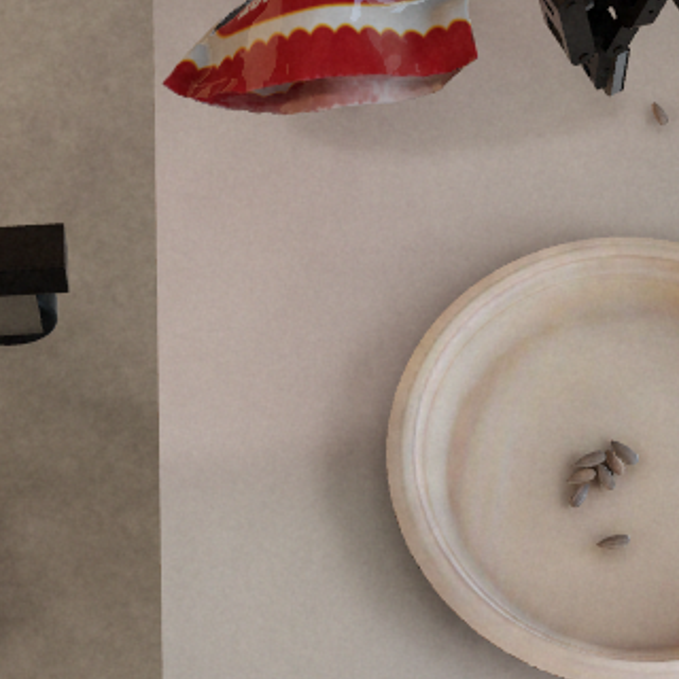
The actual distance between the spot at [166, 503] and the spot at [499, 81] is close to 0.3 m.
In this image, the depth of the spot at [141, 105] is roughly 2.1 m.
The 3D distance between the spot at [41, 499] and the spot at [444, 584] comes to 0.9 m.
